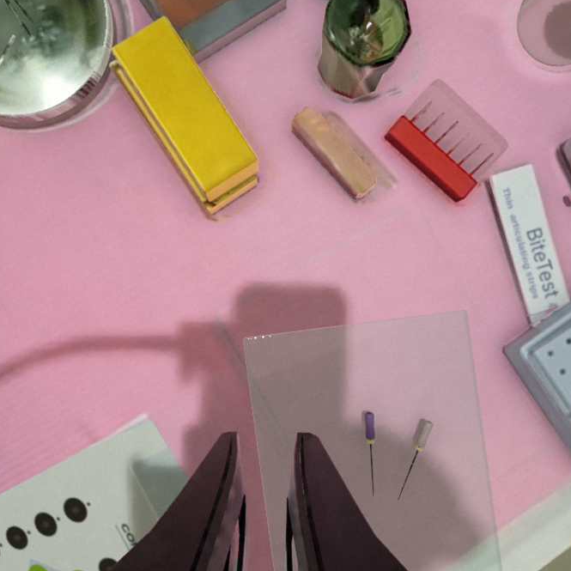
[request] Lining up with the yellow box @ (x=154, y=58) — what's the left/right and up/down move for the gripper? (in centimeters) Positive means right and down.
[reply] (-4.0, -7.4)
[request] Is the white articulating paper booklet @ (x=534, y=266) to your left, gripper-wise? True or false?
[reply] False
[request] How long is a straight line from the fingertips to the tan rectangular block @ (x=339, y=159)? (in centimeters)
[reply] 12.4
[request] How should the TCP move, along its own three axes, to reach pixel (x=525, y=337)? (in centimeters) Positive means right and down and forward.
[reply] (10.1, 2.4, 8.5)
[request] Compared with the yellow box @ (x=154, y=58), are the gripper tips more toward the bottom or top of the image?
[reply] Bottom
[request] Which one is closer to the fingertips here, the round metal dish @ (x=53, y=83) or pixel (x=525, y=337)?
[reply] pixel (x=525, y=337)
